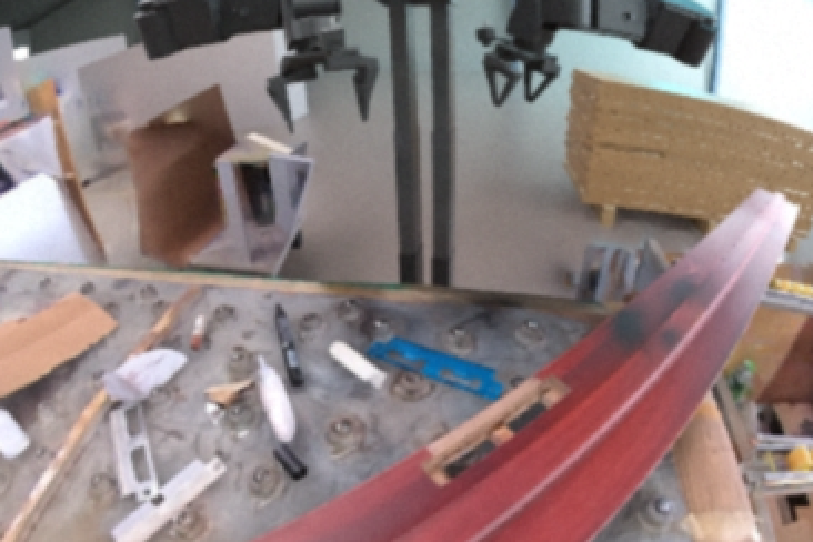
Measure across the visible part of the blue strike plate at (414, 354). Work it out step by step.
Real size ≈ 14.4 cm
Opposite edges: (372, 344), (504, 388)
Apparent size = √((504 - 372)² + (388 - 344)²) = 139 px
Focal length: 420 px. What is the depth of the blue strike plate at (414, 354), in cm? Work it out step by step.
Depth = focal length · real size / apparent size = 420 · 14.4 / 139 = 43.5 cm
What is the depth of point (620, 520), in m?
0.262
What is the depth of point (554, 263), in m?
2.215
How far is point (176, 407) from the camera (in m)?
0.378
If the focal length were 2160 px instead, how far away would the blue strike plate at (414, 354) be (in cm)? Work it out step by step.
Depth = focal length · real size / apparent size = 2160 · 14.4 / 139 = 223.8 cm
